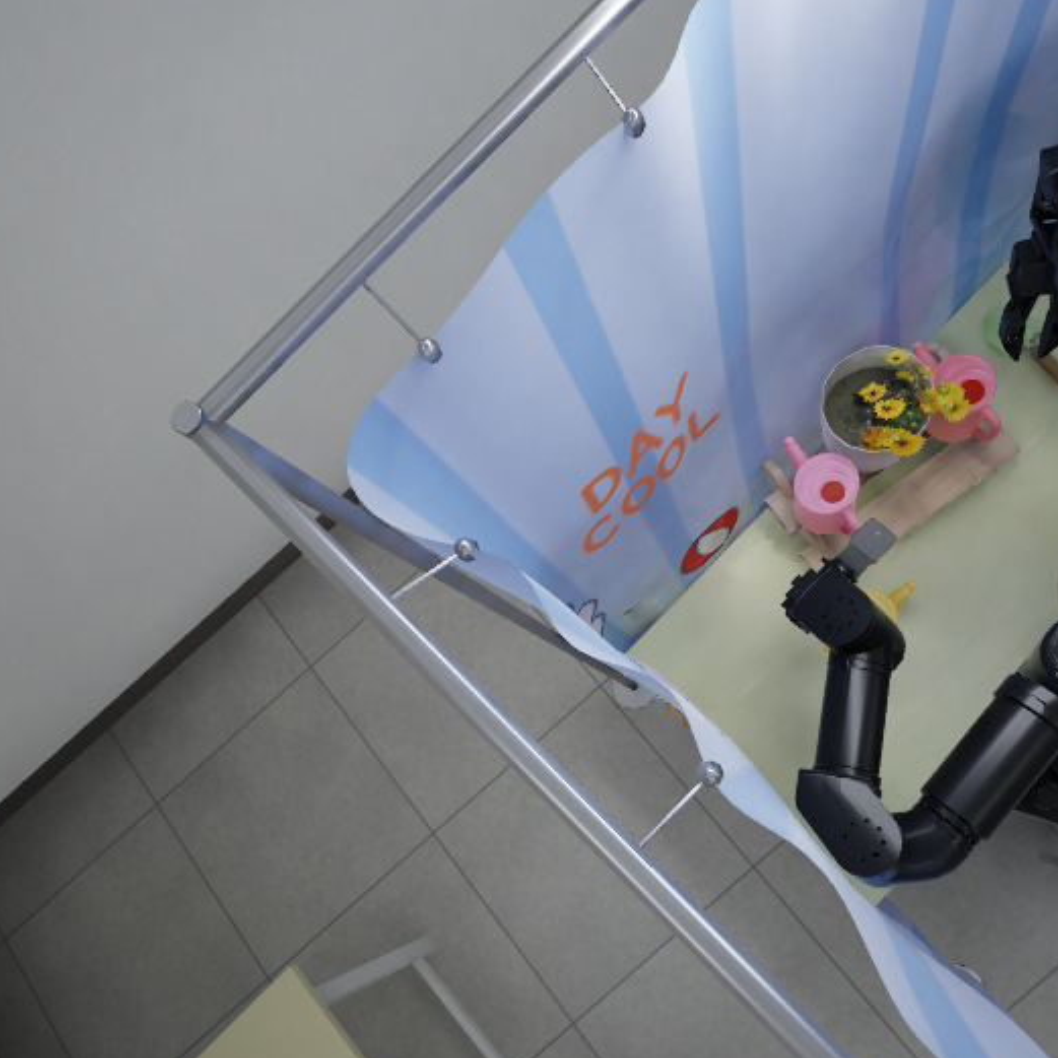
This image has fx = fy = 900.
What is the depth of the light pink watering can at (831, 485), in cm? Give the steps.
Real span ≈ 9.7 cm
Opposite edges: (794, 491), (858, 481)
Span in the image = √((858 - 794)² + (491 - 481)²) = 65 px
Distance from the camera = focal length × real span / span in the image = 900 × 9.7 / 65 = 134.3 cm
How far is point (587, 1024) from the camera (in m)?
2.253
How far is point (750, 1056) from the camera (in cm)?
216.6
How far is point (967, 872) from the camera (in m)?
2.146
